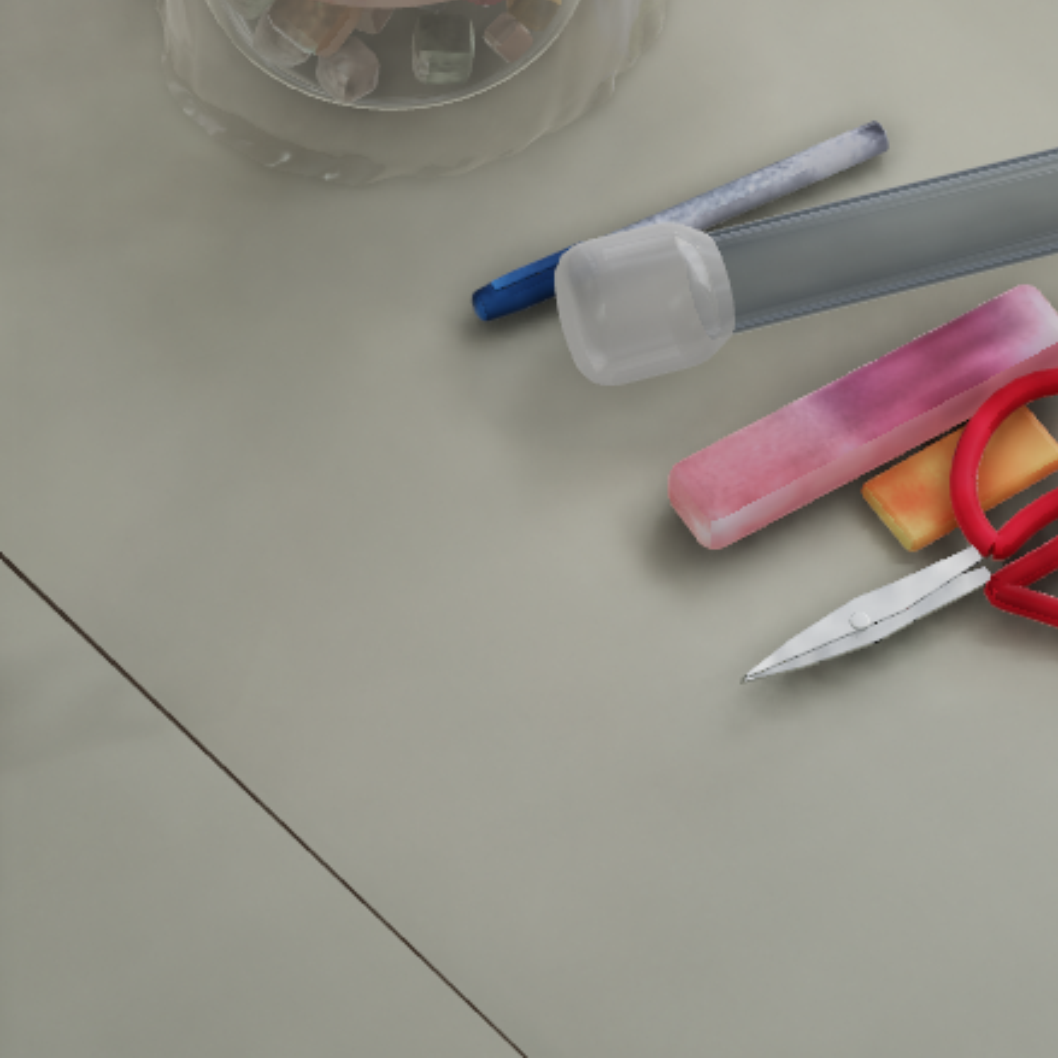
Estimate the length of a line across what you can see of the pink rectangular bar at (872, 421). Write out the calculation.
Real span ≈ 2.9 cm
Endpoints: (847, 374), (892, 457)
Span in pixels = √((892 − 847)² + (457 − 374)²) = 94 px
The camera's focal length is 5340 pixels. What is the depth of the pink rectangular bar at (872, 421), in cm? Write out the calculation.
Distance = focal length × real span / span in pixels = 5340 × 2.9 / 94 = 164.7 cm
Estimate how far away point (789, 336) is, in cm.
167.2
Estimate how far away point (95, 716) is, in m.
1.587
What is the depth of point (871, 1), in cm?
174.6
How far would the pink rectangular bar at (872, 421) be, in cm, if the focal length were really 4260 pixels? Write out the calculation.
Distance = focal length × real span / span in pixels = 4260 × 2.9 / 94 = 131.4 cm
